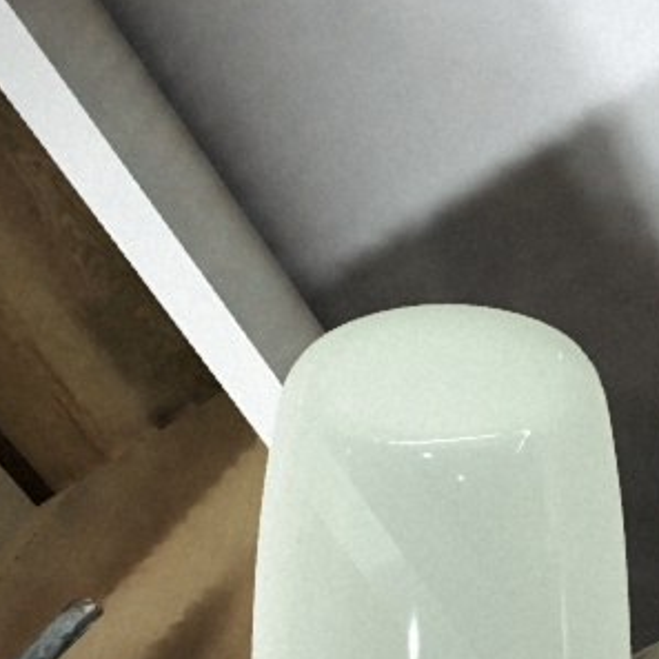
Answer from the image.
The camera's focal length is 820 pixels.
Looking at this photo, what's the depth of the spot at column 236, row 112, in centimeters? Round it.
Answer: 26 cm
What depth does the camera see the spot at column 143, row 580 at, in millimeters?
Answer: 536 mm
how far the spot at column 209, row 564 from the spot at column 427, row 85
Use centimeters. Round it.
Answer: 33 cm
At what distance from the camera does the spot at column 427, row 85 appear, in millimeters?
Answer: 257 mm
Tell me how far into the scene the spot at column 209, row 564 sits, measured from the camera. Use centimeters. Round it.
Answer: 49 cm
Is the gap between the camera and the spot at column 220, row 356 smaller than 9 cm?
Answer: no
